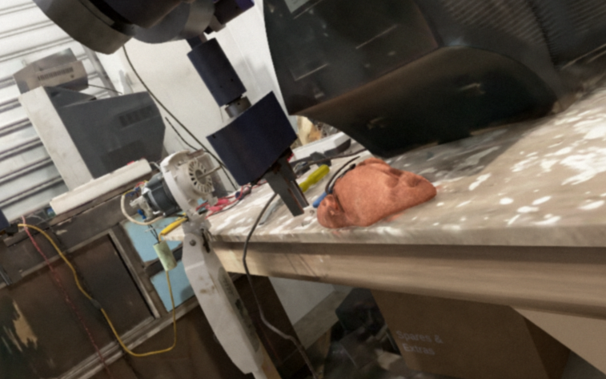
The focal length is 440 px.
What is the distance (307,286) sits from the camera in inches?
89.73

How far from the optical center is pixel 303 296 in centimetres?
225.9

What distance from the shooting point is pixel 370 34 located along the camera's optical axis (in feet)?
1.82

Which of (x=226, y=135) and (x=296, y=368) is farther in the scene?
(x=296, y=368)

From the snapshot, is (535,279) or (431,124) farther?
(431,124)

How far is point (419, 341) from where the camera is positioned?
4.702 feet

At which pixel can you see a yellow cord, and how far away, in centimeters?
[98, 304], 131.8 centimeters

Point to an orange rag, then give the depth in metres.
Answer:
[363,189], 0.573 metres

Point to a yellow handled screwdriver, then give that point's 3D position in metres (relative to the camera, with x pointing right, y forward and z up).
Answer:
(309, 183), at (0.014, 0.939, 0.014)

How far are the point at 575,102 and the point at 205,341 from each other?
131.9 cm

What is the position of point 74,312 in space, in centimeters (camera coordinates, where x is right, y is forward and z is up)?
(-69.4, 132.4, -37.4)

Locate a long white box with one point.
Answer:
(68, 203)

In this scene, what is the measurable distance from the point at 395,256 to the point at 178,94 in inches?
64.69

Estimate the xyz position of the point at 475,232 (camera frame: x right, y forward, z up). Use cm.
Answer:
(17.0, 43.4, -4.3)

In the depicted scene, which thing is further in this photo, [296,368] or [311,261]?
[296,368]

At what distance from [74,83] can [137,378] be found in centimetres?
103.6

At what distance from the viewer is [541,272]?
445mm

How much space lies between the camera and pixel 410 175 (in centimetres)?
57.6

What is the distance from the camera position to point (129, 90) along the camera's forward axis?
6.324ft

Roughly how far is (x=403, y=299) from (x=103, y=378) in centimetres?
96.2

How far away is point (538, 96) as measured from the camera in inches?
24.78
